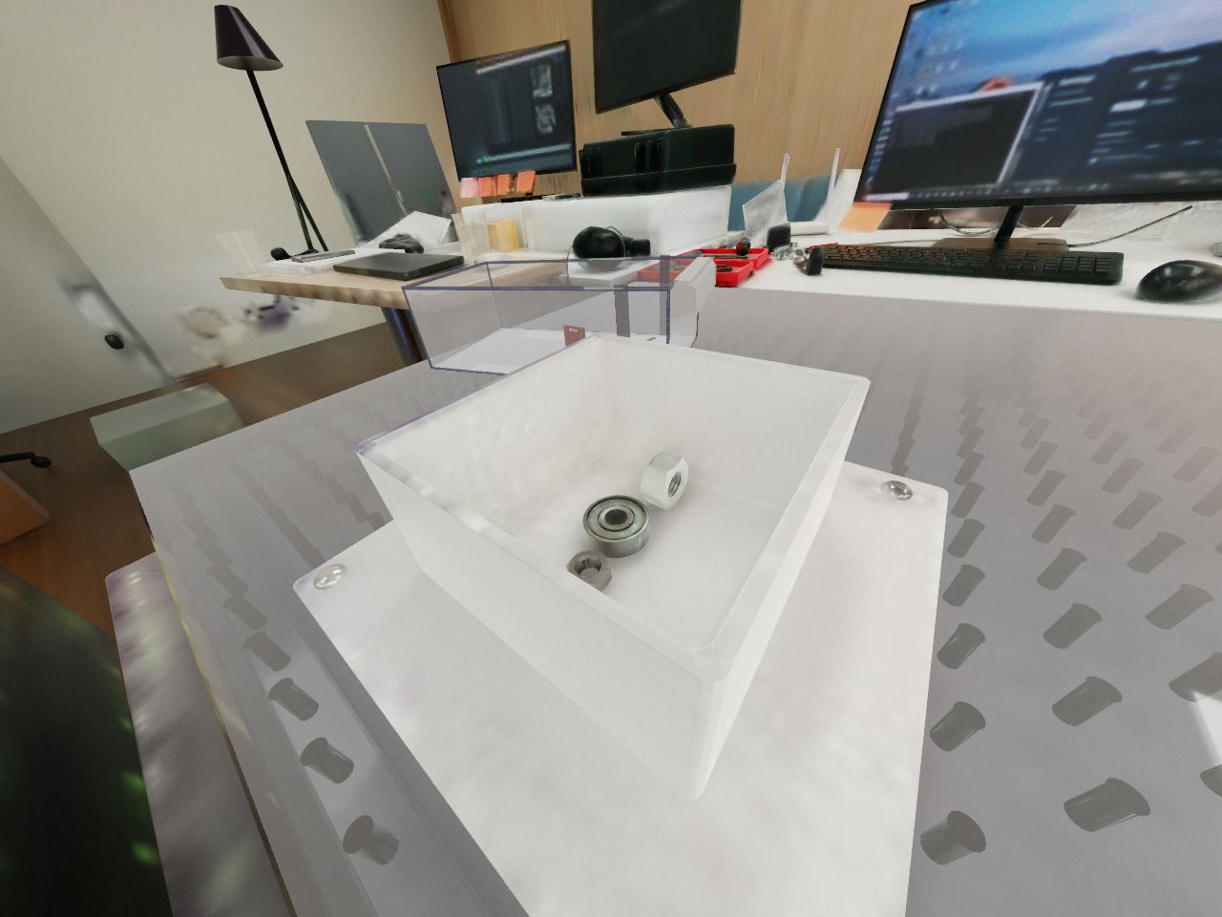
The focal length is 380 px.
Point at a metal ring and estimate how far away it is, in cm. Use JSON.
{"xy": [616, 506], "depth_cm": 14.0}
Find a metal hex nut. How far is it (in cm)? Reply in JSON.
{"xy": [663, 473], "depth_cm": 13.8}
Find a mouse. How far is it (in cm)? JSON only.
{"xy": [1185, 280], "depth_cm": 45.2}
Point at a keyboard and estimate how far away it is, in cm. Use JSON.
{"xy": [853, 254], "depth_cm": 77.1}
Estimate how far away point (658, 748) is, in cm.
7.4
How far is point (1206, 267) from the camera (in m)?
0.450
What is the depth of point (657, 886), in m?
0.070
